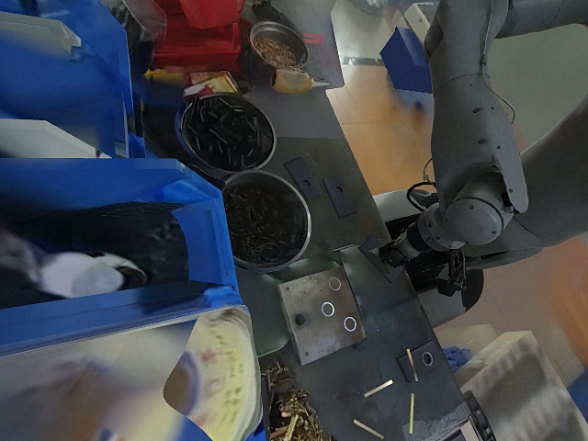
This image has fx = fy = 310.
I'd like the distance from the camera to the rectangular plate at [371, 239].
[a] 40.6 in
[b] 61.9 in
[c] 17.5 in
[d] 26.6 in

d

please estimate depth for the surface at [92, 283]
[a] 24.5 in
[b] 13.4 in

b

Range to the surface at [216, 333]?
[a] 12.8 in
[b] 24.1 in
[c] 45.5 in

a

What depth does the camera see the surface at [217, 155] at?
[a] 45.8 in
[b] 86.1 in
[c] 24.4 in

c

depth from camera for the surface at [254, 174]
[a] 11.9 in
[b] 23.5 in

b

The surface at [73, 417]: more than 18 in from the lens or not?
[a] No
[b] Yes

a

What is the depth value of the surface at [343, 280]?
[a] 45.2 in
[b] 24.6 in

b

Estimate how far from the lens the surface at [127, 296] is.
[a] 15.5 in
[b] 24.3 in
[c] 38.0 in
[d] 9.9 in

d

